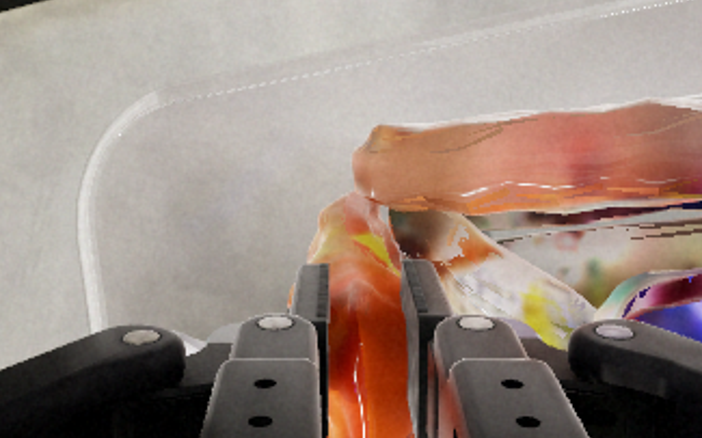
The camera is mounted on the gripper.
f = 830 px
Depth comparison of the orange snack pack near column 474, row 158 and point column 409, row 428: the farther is the orange snack pack near column 474, row 158.
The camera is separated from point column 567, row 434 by 8 centimeters.
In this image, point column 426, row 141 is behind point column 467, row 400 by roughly 12 centimeters.
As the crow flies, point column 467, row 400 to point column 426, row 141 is 12 centimeters.
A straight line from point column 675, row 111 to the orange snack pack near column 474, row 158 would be 5 centimeters long.
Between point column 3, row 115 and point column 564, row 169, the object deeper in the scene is point column 3, row 115.
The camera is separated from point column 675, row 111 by 19 centimeters.
